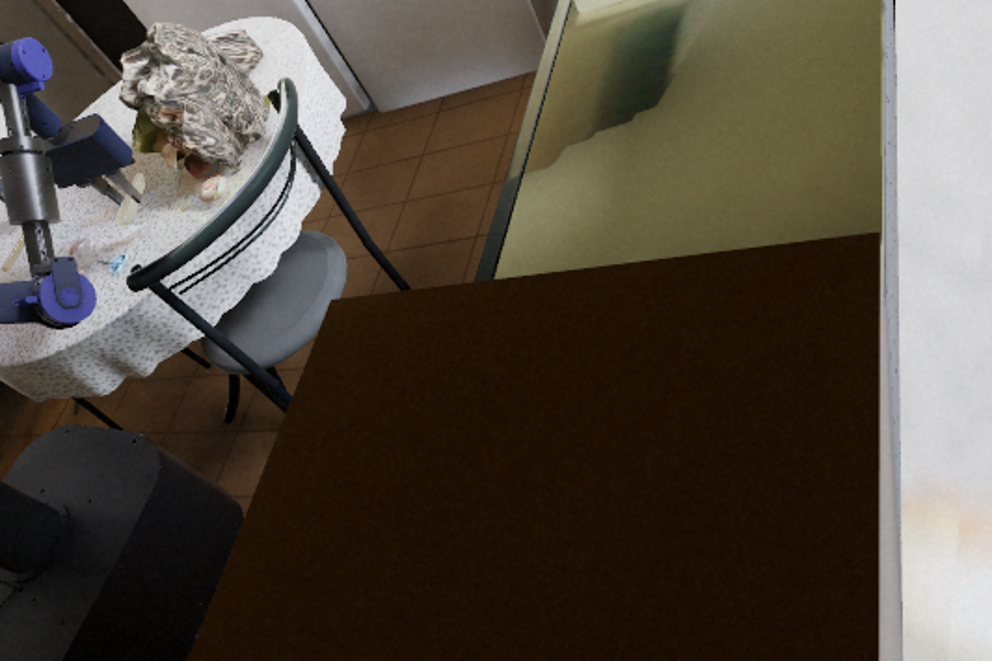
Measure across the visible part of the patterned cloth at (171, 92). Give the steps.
True size ≈ 26.2 cm
Edge pixels: (121, 89), (264, 100)
Size in the image = √((264 − 121)² + (100 − 89)²) = 143 px
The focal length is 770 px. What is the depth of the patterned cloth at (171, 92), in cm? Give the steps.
Depth = focal length × true size ÷ size in the image = 770 × 26.2 ÷ 143 = 141.1 cm
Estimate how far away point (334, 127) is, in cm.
159.8
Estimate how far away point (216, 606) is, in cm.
74.3
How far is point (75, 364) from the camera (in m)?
1.469
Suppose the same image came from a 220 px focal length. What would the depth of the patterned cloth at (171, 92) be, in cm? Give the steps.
Depth = focal length × true size ÷ size in the image = 220 × 26.2 ÷ 143 = 40.3 cm
